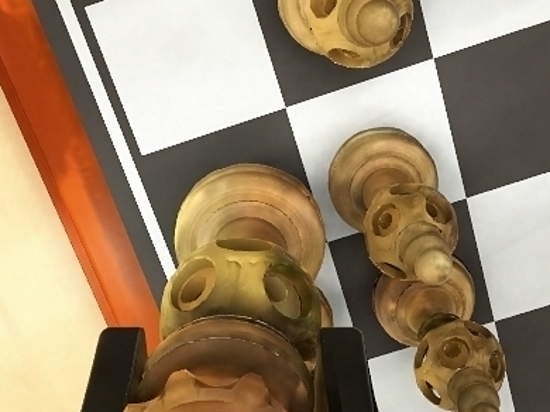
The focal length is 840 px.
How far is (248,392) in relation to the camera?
107 mm

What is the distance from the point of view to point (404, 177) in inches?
8.39

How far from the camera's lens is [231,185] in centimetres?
19.5

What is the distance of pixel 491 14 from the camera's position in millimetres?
218

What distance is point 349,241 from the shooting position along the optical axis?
23.4cm

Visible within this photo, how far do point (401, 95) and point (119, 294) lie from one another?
9.6cm

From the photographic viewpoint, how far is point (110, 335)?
0.13m

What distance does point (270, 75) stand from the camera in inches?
8.63

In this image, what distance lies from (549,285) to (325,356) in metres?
0.14

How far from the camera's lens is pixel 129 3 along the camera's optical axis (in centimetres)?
21.2

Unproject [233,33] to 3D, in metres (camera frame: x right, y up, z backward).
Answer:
(-0.011, 0.043, -0.216)

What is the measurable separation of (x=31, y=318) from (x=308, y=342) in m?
0.14

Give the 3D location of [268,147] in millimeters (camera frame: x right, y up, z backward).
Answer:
(-2, 15, -225)

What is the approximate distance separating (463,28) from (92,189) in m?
0.11

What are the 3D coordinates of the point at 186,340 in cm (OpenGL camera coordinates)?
(-1.3, -2.0, -12.3)

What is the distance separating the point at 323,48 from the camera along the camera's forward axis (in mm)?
171

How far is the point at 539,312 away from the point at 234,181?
0.11m
